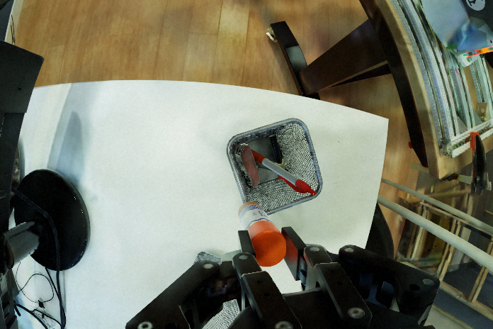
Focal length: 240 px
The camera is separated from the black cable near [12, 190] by 28.2 centimetres.
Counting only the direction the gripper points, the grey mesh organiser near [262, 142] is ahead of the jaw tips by 21.9 centimetres.
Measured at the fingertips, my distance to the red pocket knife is 16.7 centimetres.
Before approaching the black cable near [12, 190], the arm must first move 36.0 centimetres left and 1.6 centimetres up.
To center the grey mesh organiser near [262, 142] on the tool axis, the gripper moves 3.8 centimetres right and 6.7 centimetres up.
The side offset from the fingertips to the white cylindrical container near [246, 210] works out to 0.6 centimetres left.
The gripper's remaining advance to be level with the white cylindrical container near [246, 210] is 5.5 centimetres.
